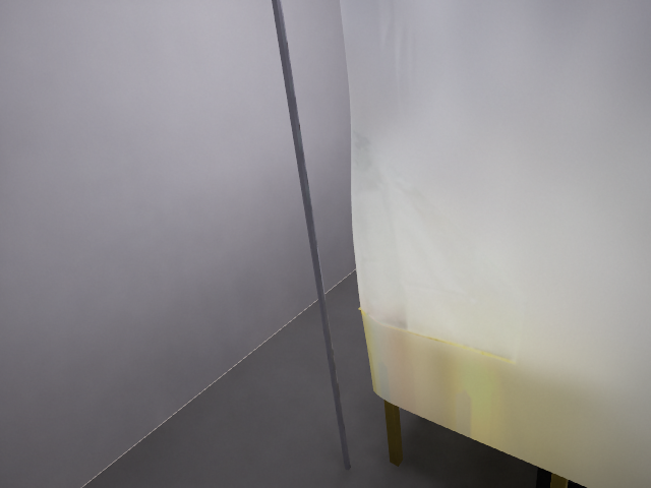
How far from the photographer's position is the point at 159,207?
1987mm

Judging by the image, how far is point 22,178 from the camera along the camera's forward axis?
155.9 cm

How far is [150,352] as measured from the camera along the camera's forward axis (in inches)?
81.72

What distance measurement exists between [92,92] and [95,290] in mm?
759

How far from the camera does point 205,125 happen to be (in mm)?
2103

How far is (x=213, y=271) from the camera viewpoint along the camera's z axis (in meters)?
2.285

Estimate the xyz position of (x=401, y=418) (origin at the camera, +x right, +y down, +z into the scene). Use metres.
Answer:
(0.338, 0.777, 2.043)

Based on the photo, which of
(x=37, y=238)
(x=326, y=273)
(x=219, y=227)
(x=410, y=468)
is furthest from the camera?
(x=326, y=273)

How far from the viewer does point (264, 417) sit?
2.150 m

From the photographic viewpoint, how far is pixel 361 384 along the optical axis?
7.424ft

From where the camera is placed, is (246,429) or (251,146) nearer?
(246,429)

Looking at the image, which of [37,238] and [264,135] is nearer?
[37,238]

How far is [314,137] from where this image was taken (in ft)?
8.923

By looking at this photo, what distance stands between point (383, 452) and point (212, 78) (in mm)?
1794

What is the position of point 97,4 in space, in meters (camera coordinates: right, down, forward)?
(-0.822, -0.862, 1.649)

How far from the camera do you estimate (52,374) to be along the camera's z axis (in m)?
1.750

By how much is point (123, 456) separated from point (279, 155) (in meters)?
1.644

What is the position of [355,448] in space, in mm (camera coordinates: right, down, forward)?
(126, 862, 1927)

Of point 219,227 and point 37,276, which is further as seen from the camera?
point 219,227

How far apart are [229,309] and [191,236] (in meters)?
0.482

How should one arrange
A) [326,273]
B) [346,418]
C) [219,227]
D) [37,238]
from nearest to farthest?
[37,238] → [346,418] → [219,227] → [326,273]

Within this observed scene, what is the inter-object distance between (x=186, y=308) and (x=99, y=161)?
2.602ft

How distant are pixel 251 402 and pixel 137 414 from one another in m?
0.519
